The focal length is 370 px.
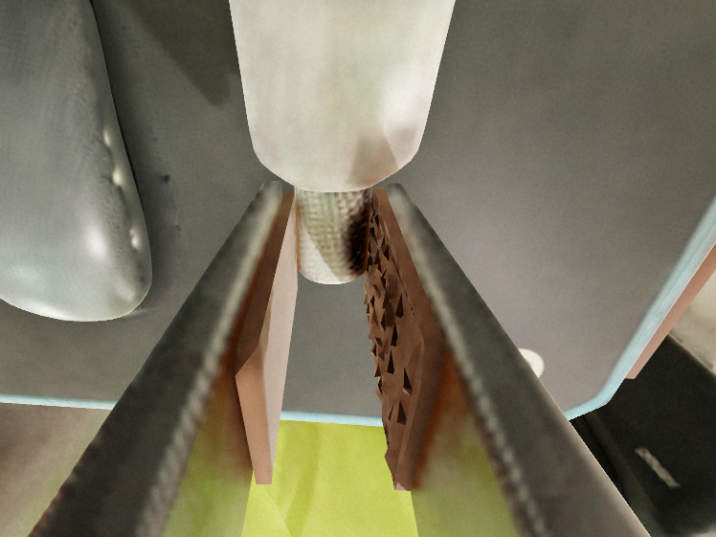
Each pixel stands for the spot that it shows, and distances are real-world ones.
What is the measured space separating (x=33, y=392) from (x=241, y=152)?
17.9 centimetres

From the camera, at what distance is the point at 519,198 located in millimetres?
136

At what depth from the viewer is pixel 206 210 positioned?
13.2cm

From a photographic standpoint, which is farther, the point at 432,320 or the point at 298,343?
the point at 298,343

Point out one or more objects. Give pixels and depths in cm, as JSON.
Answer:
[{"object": "grey mouse", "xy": [38, 59], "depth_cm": 8.6}]

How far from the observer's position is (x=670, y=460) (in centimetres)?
58.4

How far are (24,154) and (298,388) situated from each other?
0.14 metres

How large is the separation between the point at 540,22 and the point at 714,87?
5.7 centimetres

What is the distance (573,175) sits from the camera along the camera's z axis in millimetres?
133

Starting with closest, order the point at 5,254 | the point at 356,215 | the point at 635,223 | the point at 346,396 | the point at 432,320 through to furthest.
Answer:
the point at 432,320, the point at 356,215, the point at 5,254, the point at 635,223, the point at 346,396

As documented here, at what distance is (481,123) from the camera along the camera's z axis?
0.12 metres

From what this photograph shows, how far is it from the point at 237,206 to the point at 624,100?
0.13 m

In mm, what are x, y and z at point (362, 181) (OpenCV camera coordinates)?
(0, -15, 64)

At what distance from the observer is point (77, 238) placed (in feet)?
0.34

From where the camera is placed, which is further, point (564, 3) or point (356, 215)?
point (564, 3)

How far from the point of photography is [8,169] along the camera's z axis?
91mm

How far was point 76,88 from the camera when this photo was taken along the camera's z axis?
0.09 metres

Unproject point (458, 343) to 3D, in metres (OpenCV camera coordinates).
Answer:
(0.009, 0.007, 0.036)
